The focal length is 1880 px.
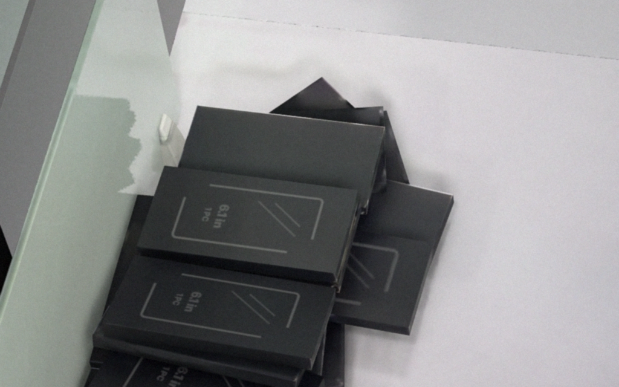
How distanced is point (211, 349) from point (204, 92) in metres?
0.389

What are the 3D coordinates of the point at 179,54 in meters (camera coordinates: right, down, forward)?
(-0.134, -0.144, 1.945)

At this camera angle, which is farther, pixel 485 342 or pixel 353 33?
pixel 353 33

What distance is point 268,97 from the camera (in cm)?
190.1

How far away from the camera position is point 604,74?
1882 millimetres

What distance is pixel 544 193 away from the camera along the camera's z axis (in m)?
1.804

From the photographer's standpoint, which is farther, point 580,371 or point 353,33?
point 353,33

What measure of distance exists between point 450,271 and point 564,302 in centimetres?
11.0

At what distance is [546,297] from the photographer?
173.6 centimetres

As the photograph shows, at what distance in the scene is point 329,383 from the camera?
1.693 metres

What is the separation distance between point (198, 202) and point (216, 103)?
8.45 inches

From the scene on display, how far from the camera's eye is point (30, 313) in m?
1.479

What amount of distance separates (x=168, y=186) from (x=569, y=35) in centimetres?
46.2

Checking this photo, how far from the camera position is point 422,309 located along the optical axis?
5.708 ft

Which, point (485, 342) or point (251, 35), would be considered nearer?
point (485, 342)

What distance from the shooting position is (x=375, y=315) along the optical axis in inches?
65.07

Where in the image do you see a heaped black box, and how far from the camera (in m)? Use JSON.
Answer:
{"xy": [213, 308], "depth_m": 1.631}

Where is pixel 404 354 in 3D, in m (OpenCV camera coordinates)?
(0.086, 0.146, 1.714)
